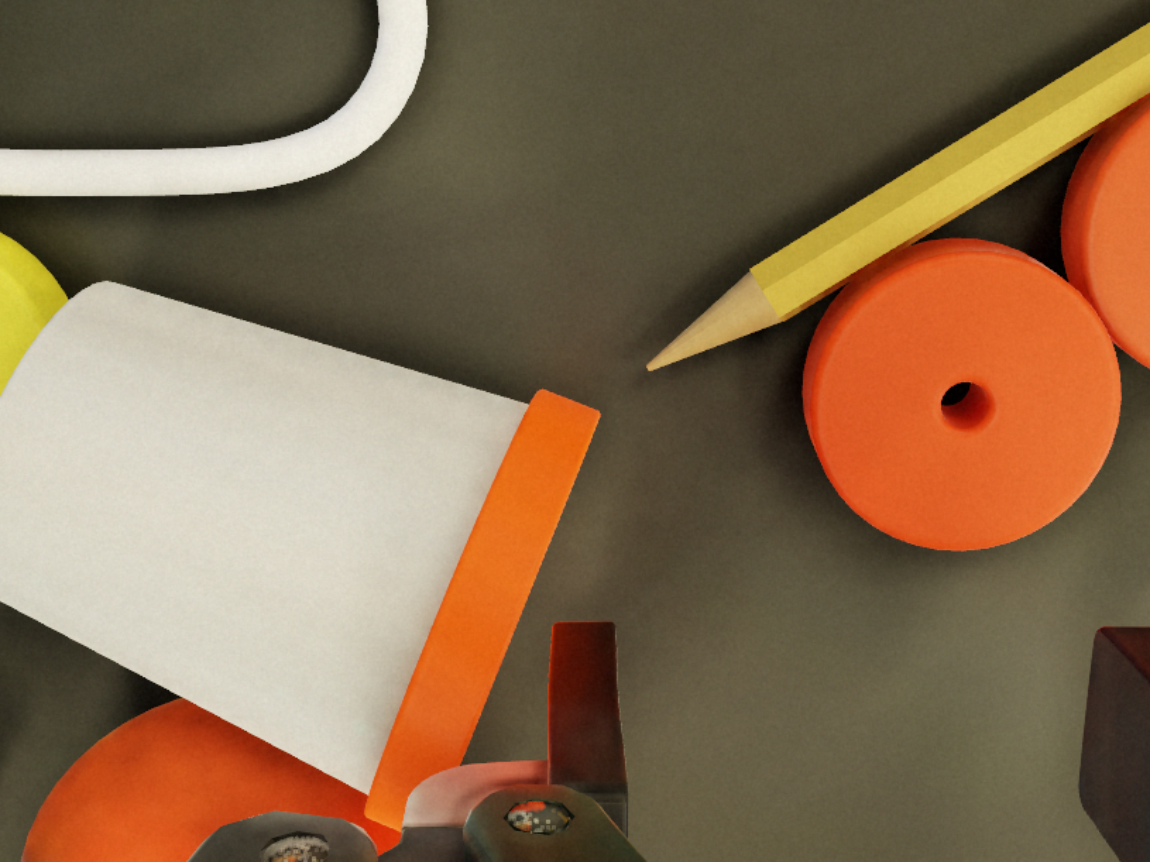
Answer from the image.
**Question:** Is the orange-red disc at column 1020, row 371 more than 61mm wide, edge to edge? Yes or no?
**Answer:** no

